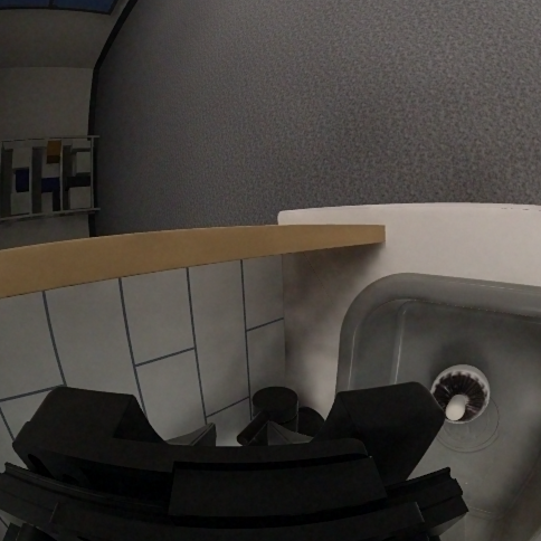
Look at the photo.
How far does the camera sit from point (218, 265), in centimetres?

16.2 cm

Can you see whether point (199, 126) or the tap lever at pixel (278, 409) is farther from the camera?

point (199, 126)

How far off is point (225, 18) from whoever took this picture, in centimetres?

108.8 cm

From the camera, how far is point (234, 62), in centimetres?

109.9 cm

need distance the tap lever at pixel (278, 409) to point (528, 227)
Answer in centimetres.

15.9 cm

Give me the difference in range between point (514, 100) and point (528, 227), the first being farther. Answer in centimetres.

34.6 cm

